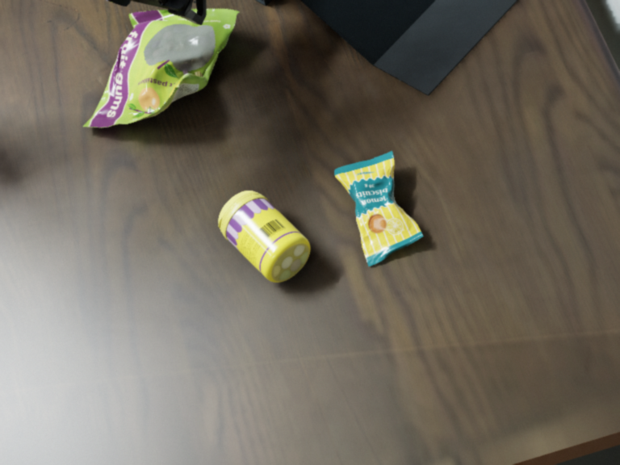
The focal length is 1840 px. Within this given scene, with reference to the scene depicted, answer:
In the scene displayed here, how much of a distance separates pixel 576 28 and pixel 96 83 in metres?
0.543

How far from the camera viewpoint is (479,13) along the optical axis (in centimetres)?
205.9

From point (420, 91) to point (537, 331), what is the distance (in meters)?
0.334

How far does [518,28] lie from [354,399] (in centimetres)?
49.2

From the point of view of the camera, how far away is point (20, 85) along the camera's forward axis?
2.106 metres

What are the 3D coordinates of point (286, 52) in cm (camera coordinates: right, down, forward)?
(-2.6, -20.4, 207.3)

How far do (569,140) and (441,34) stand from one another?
0.680ft

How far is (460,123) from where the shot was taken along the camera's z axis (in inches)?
77.87

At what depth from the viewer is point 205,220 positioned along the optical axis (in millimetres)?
1957

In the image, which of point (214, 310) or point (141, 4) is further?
point (141, 4)

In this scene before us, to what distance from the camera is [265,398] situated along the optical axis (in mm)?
1822

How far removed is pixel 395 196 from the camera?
6.354 ft

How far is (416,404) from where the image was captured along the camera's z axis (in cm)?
179.2

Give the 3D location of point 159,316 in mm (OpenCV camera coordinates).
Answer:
(-155, 87, 1897)

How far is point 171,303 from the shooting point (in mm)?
1904

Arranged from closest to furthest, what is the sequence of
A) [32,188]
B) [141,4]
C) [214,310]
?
[214,310], [32,188], [141,4]

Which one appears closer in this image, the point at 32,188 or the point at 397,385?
the point at 397,385
